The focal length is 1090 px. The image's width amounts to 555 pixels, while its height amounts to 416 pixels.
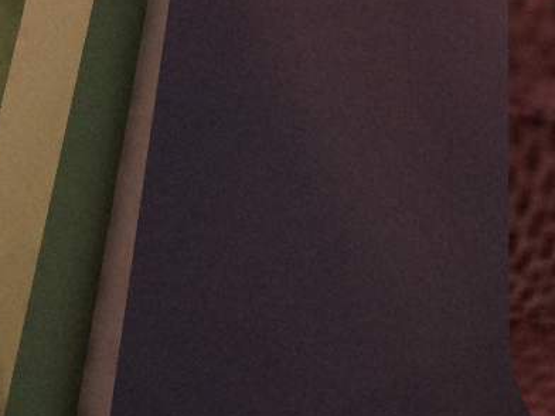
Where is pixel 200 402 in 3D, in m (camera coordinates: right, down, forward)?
(-0.005, 0.013, 0.077)

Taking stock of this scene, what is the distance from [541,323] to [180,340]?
0.241 m

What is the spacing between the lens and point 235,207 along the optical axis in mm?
88

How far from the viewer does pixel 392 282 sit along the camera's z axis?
0.092 metres

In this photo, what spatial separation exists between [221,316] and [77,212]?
0.051ft

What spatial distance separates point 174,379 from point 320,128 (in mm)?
30

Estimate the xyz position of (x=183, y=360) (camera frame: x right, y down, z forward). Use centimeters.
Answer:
(-0.7, 1.1, 7.8)

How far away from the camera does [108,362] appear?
0.077 m

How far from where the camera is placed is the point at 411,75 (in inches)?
4.27

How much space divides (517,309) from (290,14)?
213mm

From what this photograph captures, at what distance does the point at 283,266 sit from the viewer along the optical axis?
8.7cm

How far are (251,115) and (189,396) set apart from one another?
2.8 cm

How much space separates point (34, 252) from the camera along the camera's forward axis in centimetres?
8.6

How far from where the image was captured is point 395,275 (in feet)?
0.304

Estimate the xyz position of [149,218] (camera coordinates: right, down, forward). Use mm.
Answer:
(-10, 1, 83)

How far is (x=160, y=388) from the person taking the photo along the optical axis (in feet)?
0.248

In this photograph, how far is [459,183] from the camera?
103mm

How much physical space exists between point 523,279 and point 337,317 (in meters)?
0.215
